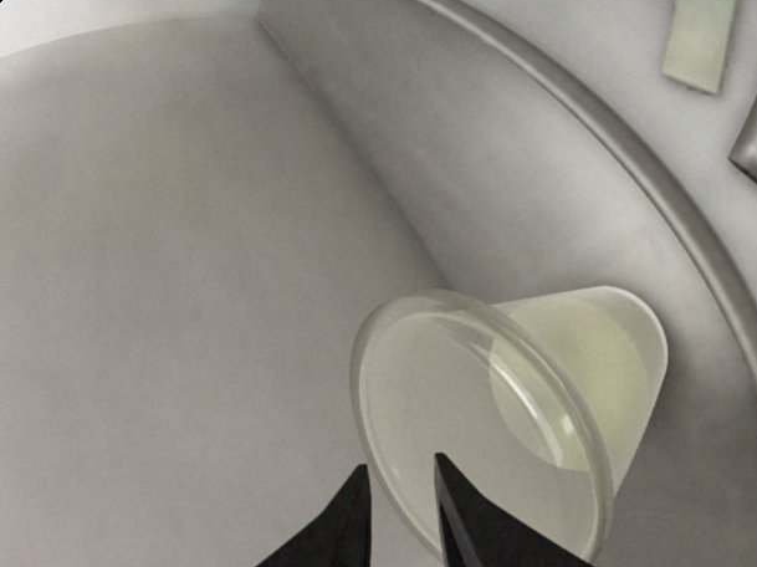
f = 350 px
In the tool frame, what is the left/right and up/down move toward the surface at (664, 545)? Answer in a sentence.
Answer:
You'd go 19.3 cm to the right and 12.5 cm down.
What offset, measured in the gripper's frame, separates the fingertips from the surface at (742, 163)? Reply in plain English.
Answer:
Looks like 14.4 cm to the right, 11.7 cm up and 1.8 cm forward.
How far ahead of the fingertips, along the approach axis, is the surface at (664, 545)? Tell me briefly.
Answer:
Roughly 1.5 cm.
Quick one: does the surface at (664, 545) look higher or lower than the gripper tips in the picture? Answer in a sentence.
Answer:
In the picture, the surface at (664, 545) appears lower than the gripper tips.
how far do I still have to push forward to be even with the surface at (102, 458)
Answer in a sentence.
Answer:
I'd say 3.7 cm.
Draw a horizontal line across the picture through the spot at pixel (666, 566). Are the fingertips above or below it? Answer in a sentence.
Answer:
In the picture, the fingertips are above the spot at pixel (666, 566).
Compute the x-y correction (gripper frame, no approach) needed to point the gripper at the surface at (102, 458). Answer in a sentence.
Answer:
The alignment correction needed for the surface at (102, 458) in gripper coordinates is 18.6 cm to the left and 5.0 cm down.
